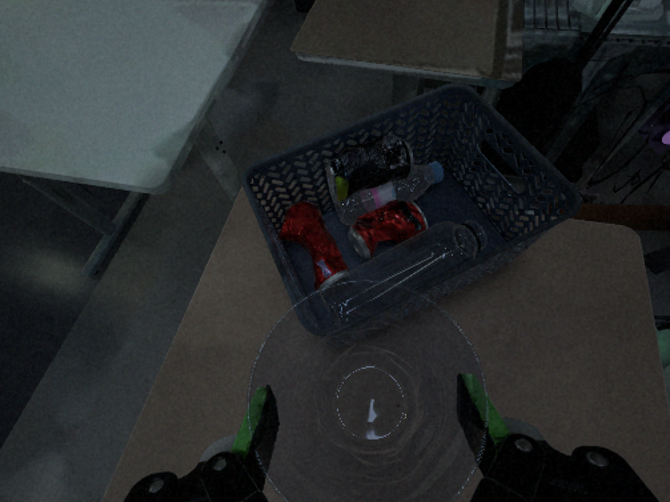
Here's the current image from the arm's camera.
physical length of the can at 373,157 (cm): 11.3
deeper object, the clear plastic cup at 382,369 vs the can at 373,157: can
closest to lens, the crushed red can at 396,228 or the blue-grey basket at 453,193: crushed red can
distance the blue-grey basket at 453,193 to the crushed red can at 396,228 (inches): 5.3
